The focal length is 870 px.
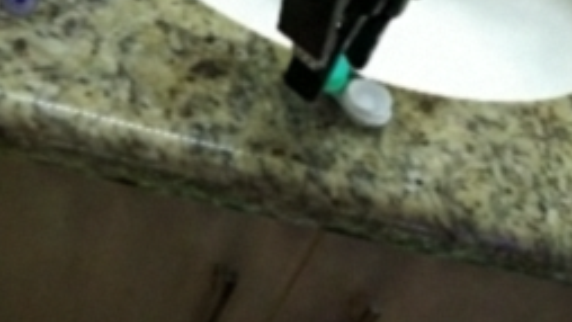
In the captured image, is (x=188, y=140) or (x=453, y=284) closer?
(x=188, y=140)

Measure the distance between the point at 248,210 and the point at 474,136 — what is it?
5.72 inches

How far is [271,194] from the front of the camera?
440 millimetres

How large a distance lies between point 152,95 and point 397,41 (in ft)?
1.337

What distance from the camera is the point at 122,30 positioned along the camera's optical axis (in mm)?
464

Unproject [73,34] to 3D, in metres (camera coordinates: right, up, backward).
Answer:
(-0.108, 0.064, -0.450)

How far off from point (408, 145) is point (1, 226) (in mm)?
241

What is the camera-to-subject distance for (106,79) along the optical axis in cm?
43.7

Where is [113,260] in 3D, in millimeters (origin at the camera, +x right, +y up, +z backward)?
(-105, -60, -538)

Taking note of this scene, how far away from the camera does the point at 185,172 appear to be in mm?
429

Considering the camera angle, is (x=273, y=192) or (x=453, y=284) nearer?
(x=273, y=192)

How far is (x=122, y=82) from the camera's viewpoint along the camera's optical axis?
440 millimetres

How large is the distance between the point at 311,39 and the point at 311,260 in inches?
7.08

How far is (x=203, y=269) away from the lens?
54.3cm

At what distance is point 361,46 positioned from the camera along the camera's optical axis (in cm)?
47.8

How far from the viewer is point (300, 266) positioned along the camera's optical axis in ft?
1.782

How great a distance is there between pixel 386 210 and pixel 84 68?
0.168 metres

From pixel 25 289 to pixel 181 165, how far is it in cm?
19.5

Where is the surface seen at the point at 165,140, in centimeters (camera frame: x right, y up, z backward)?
(-5.8, 1.0, -42.5)

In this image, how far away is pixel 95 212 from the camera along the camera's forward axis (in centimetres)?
50.5
